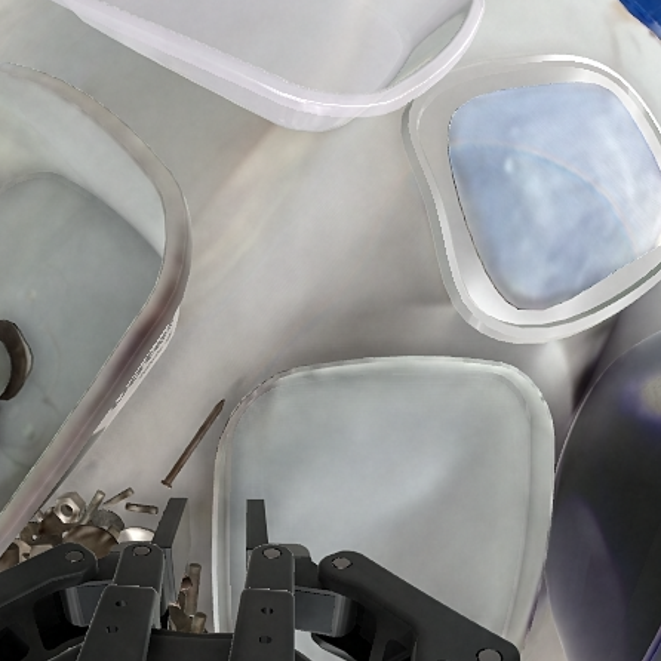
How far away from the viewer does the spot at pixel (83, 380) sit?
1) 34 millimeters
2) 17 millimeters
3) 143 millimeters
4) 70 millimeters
3

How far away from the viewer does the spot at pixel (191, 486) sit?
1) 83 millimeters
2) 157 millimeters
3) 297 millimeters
2

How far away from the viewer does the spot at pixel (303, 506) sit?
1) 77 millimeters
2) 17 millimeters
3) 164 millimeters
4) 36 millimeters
3

